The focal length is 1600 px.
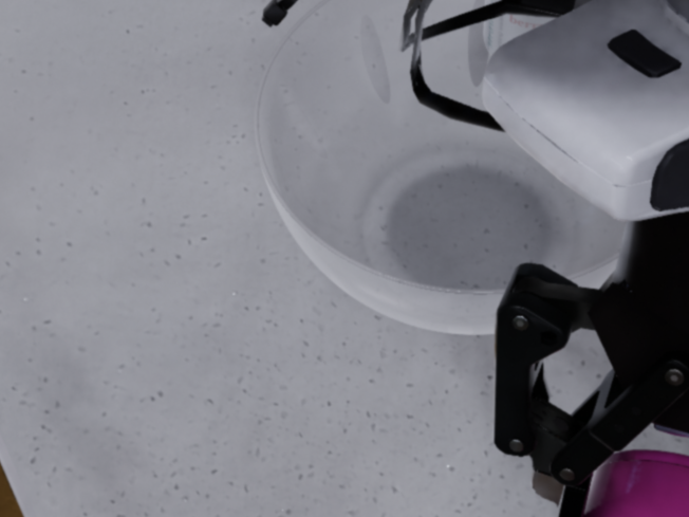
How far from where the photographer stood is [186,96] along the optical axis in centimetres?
84.7

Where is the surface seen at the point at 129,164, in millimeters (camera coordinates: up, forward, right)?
(48, 821, -111)

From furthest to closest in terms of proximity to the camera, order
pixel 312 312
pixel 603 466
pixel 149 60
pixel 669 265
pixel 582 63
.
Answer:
pixel 149 60
pixel 312 312
pixel 603 466
pixel 669 265
pixel 582 63

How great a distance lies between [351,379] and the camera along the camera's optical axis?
74.2 cm

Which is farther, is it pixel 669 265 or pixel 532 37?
pixel 669 265

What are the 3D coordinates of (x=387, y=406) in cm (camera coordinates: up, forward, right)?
(-6.8, 73.3, 2.0)

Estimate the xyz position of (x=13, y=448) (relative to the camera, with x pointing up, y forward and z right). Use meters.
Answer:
(-0.087, 0.726, -0.151)

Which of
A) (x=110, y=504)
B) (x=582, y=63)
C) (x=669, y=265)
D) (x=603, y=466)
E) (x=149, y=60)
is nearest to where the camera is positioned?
(x=582, y=63)

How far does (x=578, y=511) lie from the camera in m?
0.531

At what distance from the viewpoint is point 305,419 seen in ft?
2.396

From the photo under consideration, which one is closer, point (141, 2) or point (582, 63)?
point (582, 63)

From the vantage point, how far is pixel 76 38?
87.4cm

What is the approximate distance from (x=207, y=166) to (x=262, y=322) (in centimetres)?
10.1

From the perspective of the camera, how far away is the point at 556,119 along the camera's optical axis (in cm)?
40.0

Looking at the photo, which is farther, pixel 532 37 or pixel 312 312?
pixel 312 312

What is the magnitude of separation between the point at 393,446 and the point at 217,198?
0.550 feet

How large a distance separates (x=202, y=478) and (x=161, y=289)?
0.349 feet

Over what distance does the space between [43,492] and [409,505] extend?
16.3 cm

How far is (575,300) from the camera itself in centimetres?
49.8

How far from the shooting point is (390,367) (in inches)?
29.34

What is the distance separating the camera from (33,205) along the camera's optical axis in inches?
31.78

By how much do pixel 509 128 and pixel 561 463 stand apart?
5.71 inches

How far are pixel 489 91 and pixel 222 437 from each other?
0.339m
